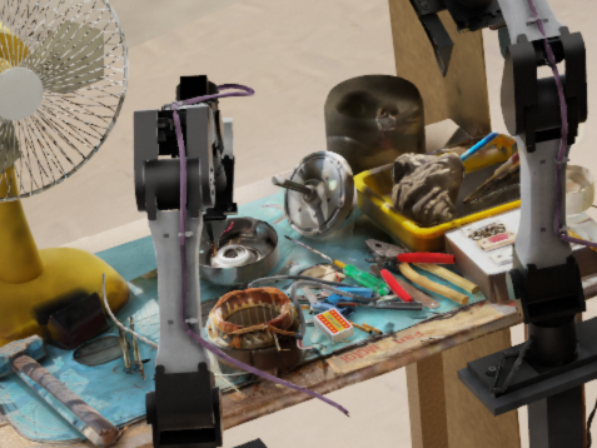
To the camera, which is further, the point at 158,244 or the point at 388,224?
the point at 388,224

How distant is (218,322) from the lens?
3301 millimetres

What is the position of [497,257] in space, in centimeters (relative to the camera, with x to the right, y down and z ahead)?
(26.5, 4.4, 341.1)

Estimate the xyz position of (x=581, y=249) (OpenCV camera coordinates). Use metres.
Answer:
(0.378, 0.034, 3.422)

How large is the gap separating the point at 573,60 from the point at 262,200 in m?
0.784

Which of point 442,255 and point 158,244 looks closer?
point 158,244

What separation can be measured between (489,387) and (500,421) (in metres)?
0.831

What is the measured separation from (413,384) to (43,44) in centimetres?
96.2

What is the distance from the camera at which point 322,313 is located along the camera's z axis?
3390mm

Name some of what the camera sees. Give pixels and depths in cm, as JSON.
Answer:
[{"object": "green handled screwdriver", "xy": [383, 290], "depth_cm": 343.4}, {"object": "grey cable", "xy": [317, 280], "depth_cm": 347.1}, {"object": "crumpled dirty rag", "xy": [418, 192], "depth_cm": 351.6}, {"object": "silver disc", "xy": [321, 175], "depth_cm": 357.0}, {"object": "hammer", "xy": [10, 359], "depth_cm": 335.6}]

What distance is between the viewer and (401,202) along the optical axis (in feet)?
11.590

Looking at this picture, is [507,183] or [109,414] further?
[507,183]

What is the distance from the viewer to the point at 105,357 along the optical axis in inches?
133.21

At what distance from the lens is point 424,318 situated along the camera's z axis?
3.391 meters

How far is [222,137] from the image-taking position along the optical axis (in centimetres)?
333.4

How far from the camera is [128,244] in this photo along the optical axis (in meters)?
3.610

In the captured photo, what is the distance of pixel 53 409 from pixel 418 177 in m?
0.613

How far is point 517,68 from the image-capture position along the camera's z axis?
2996 millimetres
